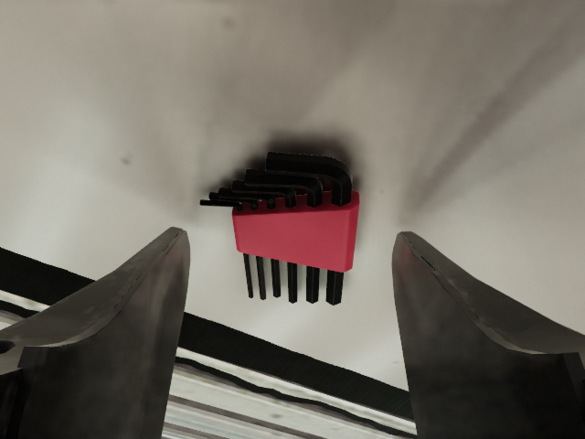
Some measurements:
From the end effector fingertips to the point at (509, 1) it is seven centimetres.
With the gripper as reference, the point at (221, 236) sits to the left.
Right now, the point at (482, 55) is six centimetres from the gripper tips.
